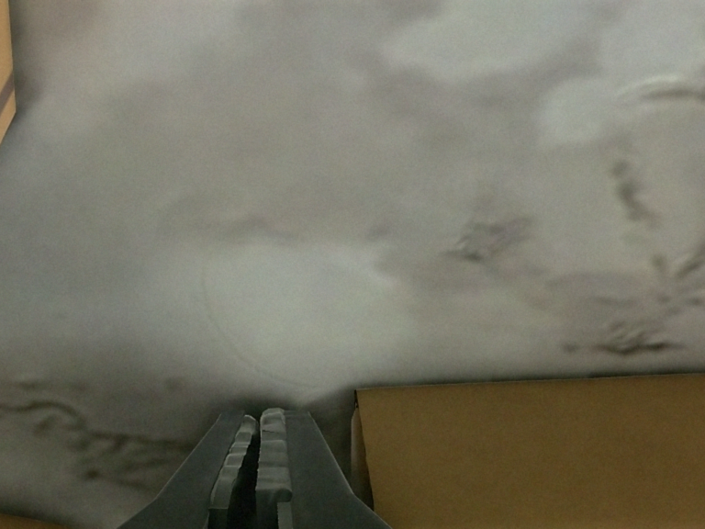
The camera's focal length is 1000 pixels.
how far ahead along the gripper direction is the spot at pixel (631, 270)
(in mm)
10 mm
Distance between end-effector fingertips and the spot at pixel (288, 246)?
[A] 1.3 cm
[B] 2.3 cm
[B] 2.3 cm
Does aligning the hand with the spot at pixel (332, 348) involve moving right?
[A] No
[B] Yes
[B] Yes
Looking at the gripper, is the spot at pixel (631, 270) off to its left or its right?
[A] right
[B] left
[A] right
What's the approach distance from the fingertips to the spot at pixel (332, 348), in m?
0.006 m
